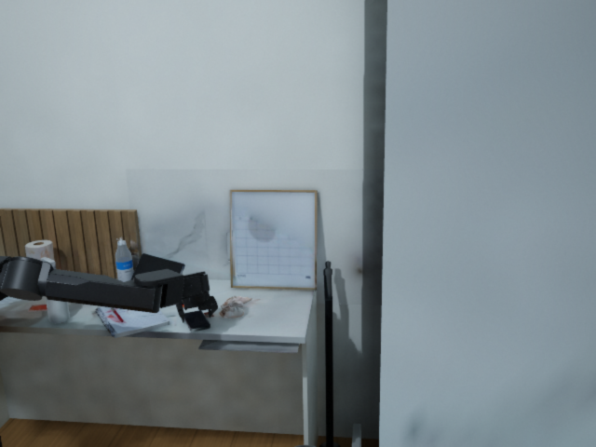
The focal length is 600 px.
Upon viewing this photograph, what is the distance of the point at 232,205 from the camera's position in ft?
8.325

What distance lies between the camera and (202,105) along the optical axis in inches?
96.67

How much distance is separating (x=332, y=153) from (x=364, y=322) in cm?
76.5

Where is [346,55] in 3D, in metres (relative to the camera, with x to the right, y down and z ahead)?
(0.190, -0.653, 2.330)

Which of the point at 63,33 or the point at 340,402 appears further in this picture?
the point at 340,402

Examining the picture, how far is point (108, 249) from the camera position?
2.653 m

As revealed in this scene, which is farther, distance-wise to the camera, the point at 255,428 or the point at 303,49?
the point at 255,428

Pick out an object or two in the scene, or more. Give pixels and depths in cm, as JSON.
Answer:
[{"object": "black rod", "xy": [330, 372], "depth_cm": 259.7}, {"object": "whiteboard calendar", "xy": [271, 239], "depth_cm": 253.1}, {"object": "black phone", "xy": [197, 318], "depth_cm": 227.1}]

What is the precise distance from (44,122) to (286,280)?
1.234m

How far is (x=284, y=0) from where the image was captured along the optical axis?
230.1 cm

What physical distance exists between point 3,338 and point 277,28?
1.965m

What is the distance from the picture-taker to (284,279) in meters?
2.542

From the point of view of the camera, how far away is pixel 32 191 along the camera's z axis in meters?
2.658

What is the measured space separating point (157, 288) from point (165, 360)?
1.081 meters

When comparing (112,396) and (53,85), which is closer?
(53,85)

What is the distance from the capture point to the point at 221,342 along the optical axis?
7.231 feet

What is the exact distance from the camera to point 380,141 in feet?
7.901

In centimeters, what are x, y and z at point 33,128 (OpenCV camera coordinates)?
(-113.7, -41.0, 257.2)
